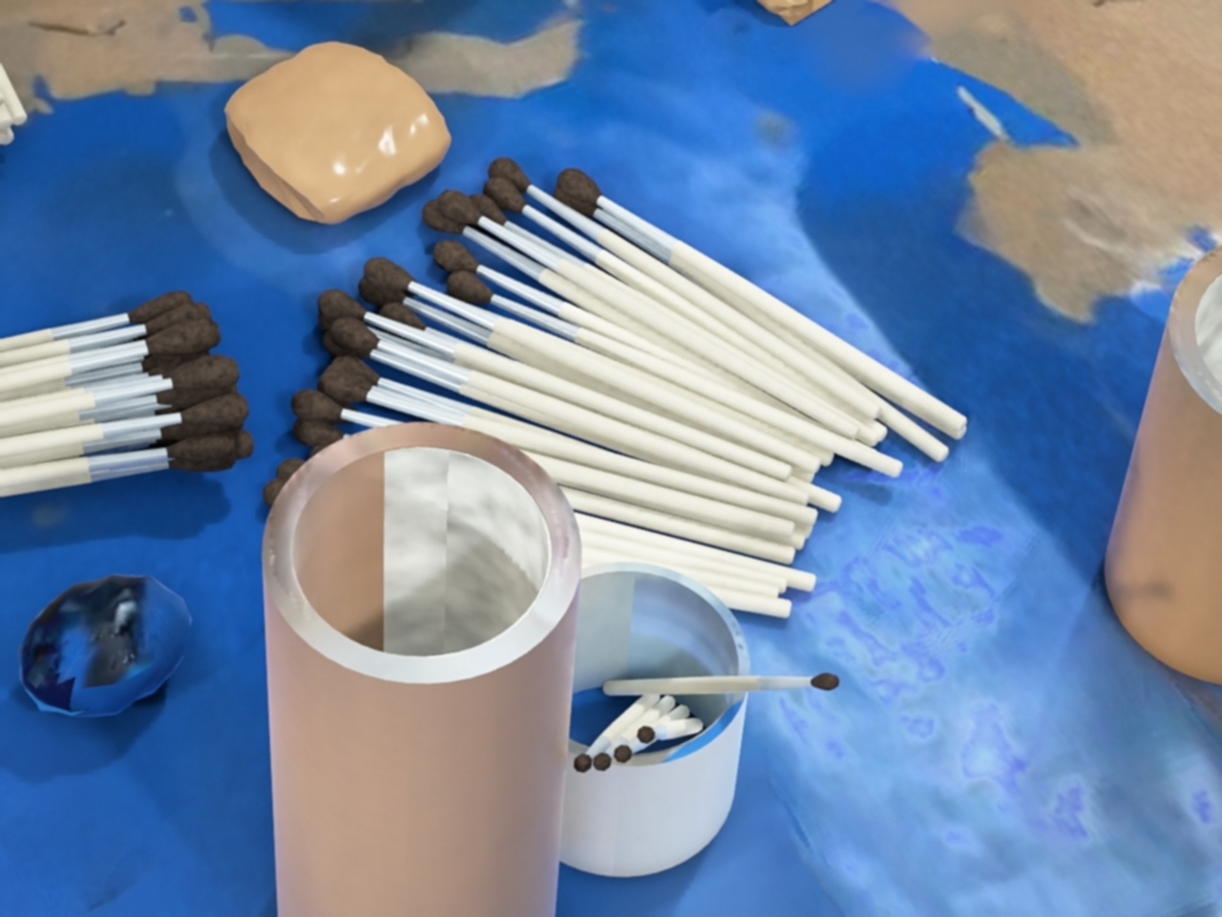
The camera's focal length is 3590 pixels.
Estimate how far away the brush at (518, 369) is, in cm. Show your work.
True span ≈ 19.4 cm
Edges: (318, 298), (791, 467)
Span in the image = √((791 − 318)² + (467 − 298)²) = 502 px
Distance = focal length × true span ÷ span in the image = 3590 × 19.4 ÷ 502 = 138.7 cm
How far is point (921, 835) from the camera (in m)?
1.273
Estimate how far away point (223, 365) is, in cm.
132.2
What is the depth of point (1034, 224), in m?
1.448
